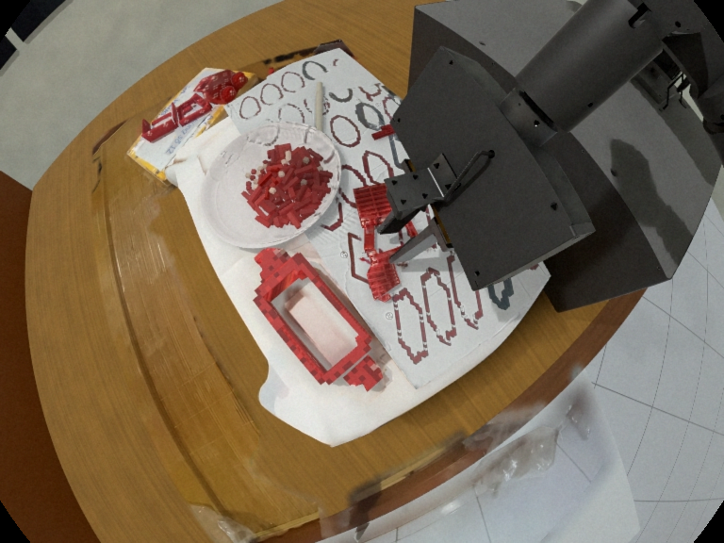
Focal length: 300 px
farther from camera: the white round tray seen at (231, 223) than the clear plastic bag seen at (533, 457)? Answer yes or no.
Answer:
no
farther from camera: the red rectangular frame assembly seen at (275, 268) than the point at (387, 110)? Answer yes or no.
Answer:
no
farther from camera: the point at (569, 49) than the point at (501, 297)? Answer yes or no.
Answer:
no
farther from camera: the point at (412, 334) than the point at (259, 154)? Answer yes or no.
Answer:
no
